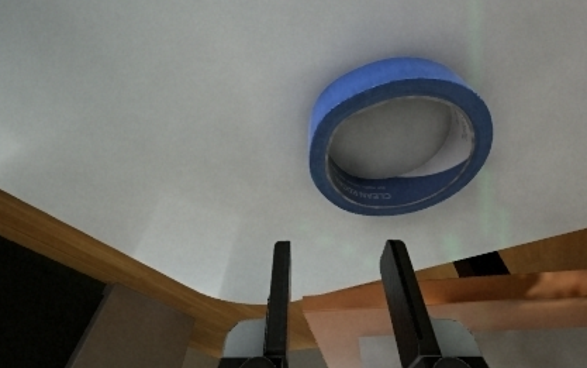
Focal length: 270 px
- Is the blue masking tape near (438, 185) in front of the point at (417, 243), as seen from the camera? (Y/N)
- Y
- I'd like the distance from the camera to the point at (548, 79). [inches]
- Maybe 5.1 inches.
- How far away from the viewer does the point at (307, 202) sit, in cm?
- Depth: 20.9 centimetres.
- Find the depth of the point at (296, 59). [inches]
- Roughly 5.1 inches.
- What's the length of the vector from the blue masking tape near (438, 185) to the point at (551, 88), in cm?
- That's roughly 7.7 centimetres.
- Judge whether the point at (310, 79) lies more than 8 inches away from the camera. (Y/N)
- N
